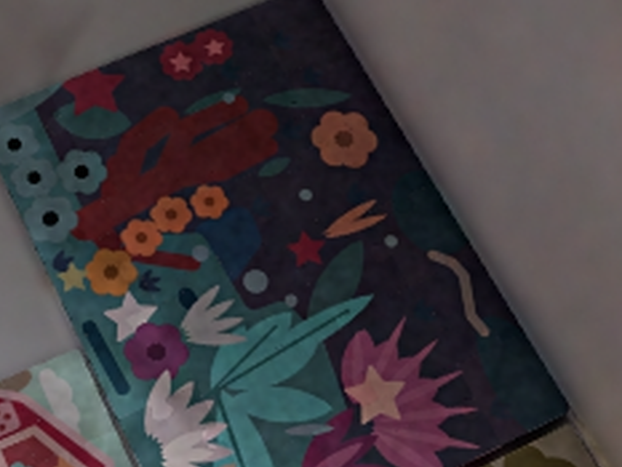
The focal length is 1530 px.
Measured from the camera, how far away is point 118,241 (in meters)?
0.88

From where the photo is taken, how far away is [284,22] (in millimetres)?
950

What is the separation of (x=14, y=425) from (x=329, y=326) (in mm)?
185

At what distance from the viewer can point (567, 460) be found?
86.3 centimetres

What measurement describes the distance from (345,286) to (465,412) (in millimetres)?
97

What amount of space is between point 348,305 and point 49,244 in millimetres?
175

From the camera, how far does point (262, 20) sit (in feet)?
3.11

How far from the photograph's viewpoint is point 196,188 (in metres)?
0.90

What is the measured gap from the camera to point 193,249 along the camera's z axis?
883mm

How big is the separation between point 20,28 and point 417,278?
28.7cm

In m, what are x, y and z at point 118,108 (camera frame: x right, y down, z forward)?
(-0.116, -0.076, 0.913)

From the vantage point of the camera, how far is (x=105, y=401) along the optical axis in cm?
84.5

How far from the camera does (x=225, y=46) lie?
0.94m

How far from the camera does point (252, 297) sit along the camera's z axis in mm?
876

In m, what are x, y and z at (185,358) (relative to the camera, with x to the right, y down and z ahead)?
(-0.070, 0.070, 0.857)

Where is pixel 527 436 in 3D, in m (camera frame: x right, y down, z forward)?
(0.119, 0.112, 0.869)
